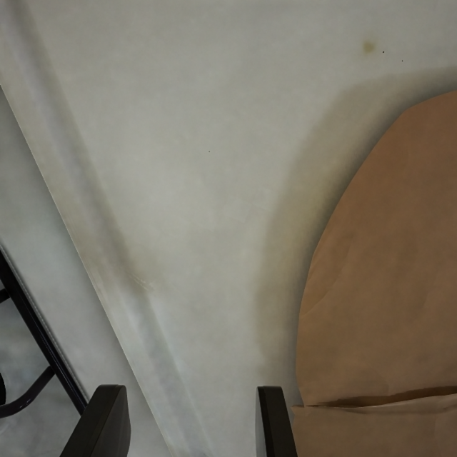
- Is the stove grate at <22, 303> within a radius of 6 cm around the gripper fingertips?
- No.
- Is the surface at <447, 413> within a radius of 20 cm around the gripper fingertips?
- Yes.
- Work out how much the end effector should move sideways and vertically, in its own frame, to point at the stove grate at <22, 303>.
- Left 10.9 cm / down 1.5 cm.
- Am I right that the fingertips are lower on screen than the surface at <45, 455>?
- No.
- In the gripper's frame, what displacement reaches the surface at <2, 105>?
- Left 10.0 cm / up 9.2 cm / forward 8.6 cm.
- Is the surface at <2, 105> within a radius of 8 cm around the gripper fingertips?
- No.
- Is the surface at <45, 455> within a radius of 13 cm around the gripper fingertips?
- No.
